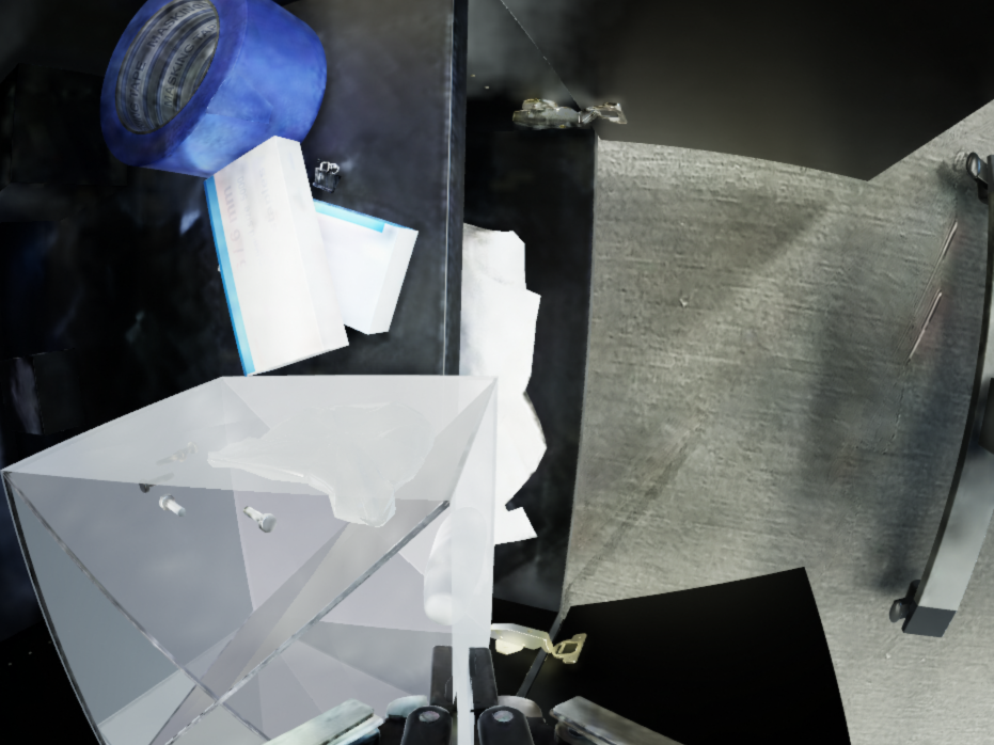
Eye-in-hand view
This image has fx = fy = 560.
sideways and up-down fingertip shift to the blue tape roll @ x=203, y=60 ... Left: 15.5 cm / up: 29.3 cm.
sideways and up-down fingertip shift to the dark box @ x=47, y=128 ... Left: 27.8 cm / up: 27.2 cm.
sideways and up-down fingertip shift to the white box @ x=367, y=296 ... Left: 4.2 cm / up: 13.1 cm.
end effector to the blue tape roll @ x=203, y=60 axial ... 13.2 cm.
